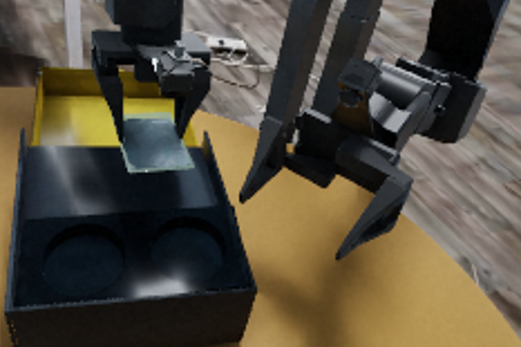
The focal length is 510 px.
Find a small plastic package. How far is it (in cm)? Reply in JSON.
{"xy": [168, 151], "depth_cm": 51.5}
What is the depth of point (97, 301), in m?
0.41
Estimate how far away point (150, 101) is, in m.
0.77
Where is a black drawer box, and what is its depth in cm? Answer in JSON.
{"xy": [157, 267], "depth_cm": 46.9}
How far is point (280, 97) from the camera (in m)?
1.02
